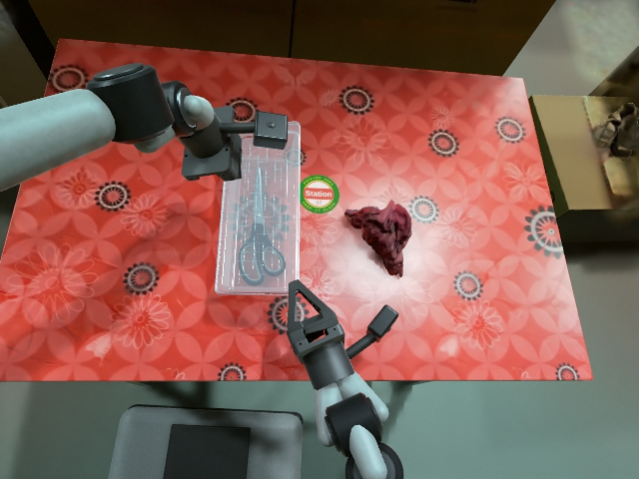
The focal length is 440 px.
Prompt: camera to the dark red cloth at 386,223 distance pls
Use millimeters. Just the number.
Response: 719

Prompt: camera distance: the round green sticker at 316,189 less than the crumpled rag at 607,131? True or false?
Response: True

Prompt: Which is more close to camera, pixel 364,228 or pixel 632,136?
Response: pixel 364,228

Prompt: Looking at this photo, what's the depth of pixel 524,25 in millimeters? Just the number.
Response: 1123

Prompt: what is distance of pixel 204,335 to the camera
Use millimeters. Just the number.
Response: 658

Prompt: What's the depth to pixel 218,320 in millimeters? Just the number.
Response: 669

